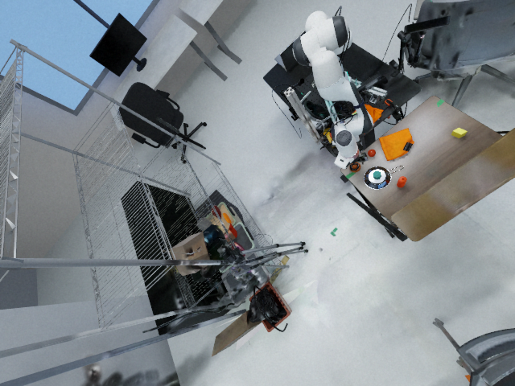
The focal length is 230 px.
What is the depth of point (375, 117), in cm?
133.6
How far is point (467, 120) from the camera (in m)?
1.135
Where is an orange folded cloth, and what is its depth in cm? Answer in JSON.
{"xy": [399, 142], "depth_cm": 124.1}
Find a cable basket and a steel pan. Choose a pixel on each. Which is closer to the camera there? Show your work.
Cable basket: at (270, 298), depth ≈ 182.3 cm
Steel pan: at (368, 182), depth ≈ 126.5 cm
Depths: 126.5 < 182.3
Closer: steel pan
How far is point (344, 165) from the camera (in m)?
1.127
